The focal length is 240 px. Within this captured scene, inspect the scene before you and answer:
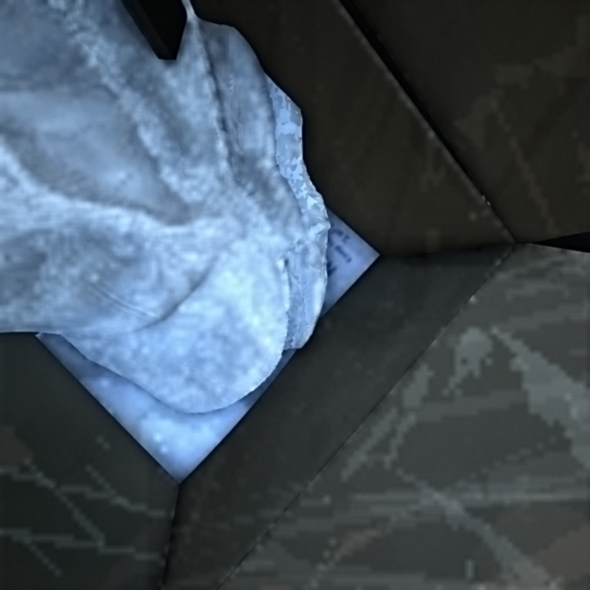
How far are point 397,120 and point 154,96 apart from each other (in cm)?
10.8

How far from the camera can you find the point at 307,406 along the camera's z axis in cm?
12.7

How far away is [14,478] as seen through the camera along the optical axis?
0.09 m

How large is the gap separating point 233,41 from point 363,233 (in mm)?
132

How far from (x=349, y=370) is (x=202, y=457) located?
115 mm

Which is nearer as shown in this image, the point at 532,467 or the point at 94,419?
the point at 532,467

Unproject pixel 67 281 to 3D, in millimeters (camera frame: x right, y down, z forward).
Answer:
(-97, -6, 103)

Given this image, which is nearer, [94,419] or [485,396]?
[485,396]

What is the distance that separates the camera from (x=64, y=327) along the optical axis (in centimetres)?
12.1

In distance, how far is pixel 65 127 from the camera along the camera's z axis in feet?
0.27

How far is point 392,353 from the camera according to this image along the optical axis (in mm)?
115

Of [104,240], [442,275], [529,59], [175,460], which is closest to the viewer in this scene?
[529,59]

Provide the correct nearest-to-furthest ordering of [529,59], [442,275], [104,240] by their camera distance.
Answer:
[529,59] < [104,240] < [442,275]

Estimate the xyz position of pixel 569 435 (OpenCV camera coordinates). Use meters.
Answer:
(0.080, 0.041, 0.071)

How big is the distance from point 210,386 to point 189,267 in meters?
0.07

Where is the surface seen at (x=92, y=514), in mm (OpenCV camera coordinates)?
(-87, 94, 104)

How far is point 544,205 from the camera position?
9.4 centimetres

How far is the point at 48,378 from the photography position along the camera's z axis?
0.15 m

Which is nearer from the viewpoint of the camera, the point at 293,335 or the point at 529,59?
the point at 529,59

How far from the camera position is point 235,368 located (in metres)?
0.14

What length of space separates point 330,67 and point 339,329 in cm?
13.5

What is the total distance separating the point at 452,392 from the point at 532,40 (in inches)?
4.27

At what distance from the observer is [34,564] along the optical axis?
3.13 inches
